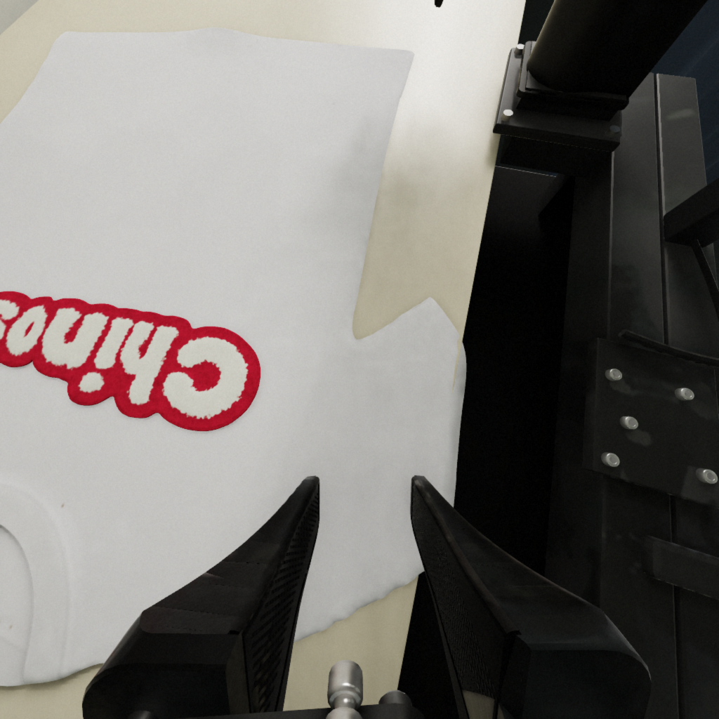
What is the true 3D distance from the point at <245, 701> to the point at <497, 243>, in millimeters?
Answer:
438 millimeters.
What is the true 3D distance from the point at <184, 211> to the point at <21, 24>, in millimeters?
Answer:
472 millimeters.
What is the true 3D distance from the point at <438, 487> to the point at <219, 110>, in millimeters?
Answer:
444 millimeters.
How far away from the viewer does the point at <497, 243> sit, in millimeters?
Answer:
336 millimeters.
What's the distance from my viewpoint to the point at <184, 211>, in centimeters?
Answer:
22.6 centimeters.
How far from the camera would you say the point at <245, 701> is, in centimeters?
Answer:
4.1 centimeters.
